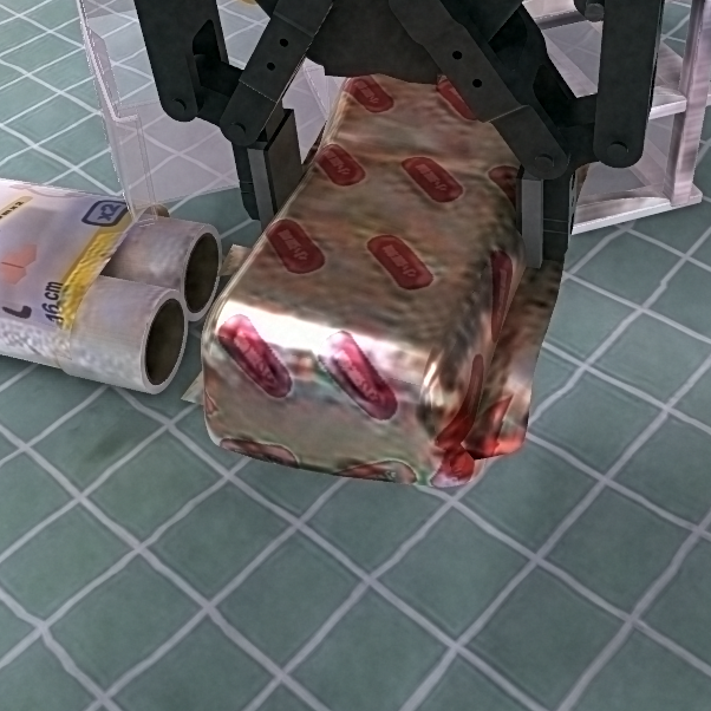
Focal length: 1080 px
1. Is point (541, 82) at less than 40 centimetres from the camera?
Yes
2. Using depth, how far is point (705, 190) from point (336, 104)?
Approximately 29.8 centimetres
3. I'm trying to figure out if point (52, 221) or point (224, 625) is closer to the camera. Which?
Point (224, 625)
